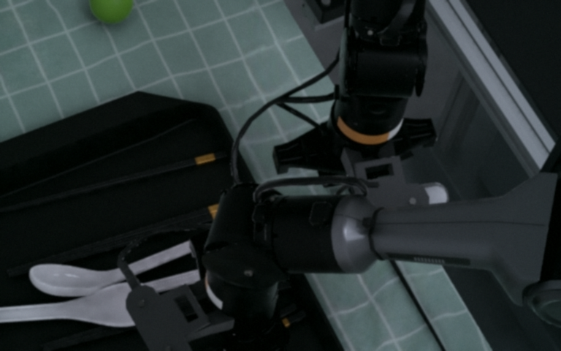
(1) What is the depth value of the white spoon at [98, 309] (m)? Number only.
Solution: 1.25
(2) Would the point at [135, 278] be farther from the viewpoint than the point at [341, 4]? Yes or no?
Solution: no
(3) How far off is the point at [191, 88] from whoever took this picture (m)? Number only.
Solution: 1.37
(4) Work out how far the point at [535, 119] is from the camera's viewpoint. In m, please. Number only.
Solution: 1.42
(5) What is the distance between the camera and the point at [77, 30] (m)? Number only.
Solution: 1.38
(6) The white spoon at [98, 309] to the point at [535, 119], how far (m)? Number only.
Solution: 0.49
